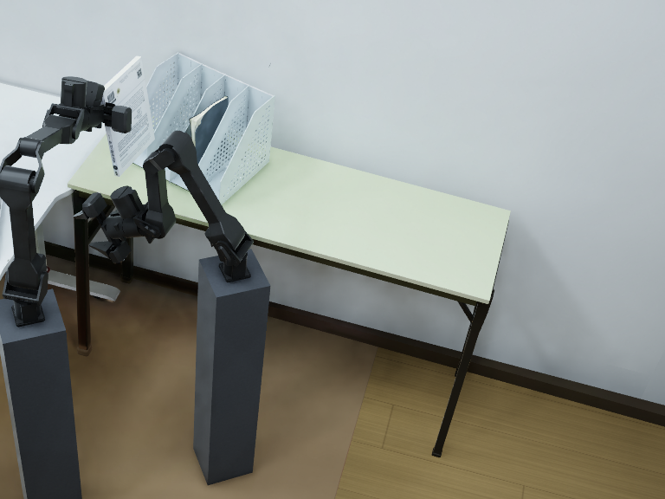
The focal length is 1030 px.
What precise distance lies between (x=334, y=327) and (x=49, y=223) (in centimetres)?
104.8

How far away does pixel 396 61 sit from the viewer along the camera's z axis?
9.203 feet

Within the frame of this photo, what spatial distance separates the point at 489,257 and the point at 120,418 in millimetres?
1241

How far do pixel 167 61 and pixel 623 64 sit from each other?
1.257m

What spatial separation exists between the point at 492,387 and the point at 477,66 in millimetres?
1179

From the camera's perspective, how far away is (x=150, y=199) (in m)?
2.484

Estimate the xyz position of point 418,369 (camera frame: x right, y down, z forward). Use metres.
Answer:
(0.290, 0.404, 3.450)

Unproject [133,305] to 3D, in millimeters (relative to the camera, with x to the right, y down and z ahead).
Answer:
(-679, 191, 3526)

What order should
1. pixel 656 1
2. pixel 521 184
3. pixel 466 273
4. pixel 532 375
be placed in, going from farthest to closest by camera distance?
pixel 532 375
pixel 521 184
pixel 466 273
pixel 656 1

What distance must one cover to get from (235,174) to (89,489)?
1.004m

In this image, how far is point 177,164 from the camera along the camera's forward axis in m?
2.359

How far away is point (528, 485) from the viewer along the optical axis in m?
3.149

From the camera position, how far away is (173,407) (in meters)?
3.225

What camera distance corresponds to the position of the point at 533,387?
3.429 m

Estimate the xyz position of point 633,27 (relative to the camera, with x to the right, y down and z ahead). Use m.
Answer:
(0.757, -0.559, 2.566)

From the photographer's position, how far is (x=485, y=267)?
9.197ft

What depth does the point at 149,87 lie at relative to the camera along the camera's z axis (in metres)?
2.902

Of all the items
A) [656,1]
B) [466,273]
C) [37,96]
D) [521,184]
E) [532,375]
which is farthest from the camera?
[532,375]

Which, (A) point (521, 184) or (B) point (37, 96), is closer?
(A) point (521, 184)

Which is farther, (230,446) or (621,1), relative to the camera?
(230,446)

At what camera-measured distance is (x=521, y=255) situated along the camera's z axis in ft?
10.259

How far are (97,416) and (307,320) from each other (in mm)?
773
